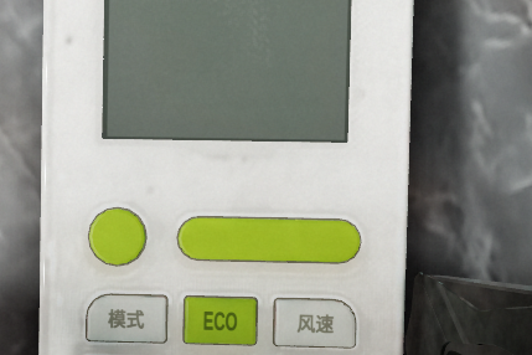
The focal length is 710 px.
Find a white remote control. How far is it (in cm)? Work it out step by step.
Pixel: (274, 58)
Edge pixels: (42, 145), (408, 153)
Apparent size = sqrt((408 - 42)^2 + (153 - 145)^2) = 366 px
Real size: about 5.4 cm
Distance = focal length * real size / apparent size = 710 * 5.4 / 366 = 10.5 cm
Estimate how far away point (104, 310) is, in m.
0.106
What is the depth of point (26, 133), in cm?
12.4
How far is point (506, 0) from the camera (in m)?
0.120
